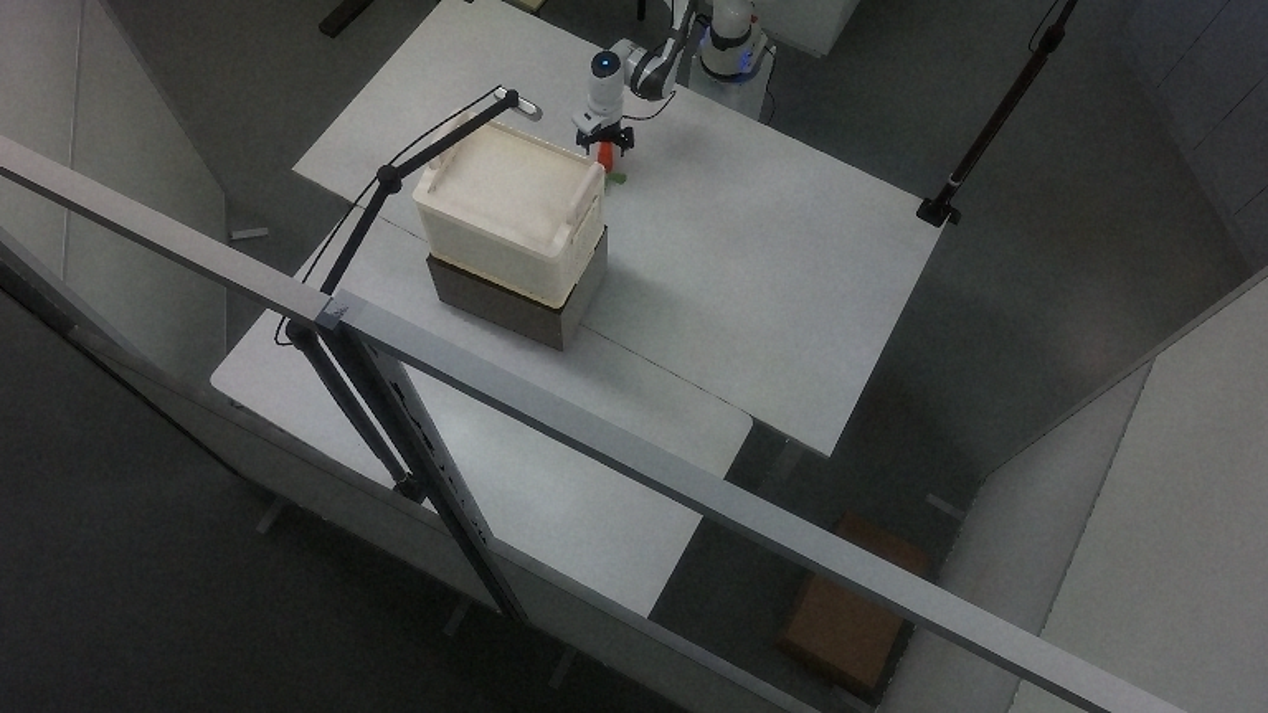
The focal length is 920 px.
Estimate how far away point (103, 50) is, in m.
2.377
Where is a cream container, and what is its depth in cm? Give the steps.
Pixel: (509, 210)
Edges: (424, 170), (596, 244)
Size in the image = √((596 - 424)² + (244 - 170)²) = 187 px
Actual size ≈ 41.7 cm
Depth = focal length · actual size / size in the image = 920 · 41.7 / 187 = 205.2 cm
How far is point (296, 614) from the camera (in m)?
2.731
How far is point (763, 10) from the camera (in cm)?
357.3
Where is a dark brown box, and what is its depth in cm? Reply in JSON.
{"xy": [529, 312], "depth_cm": 214.9}
